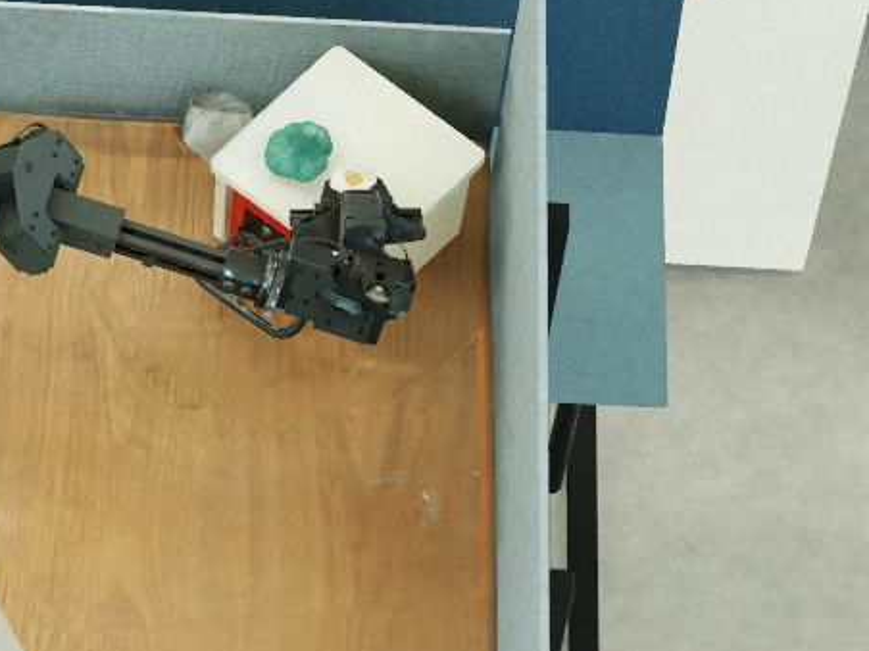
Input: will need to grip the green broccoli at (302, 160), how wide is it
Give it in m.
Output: 0.05
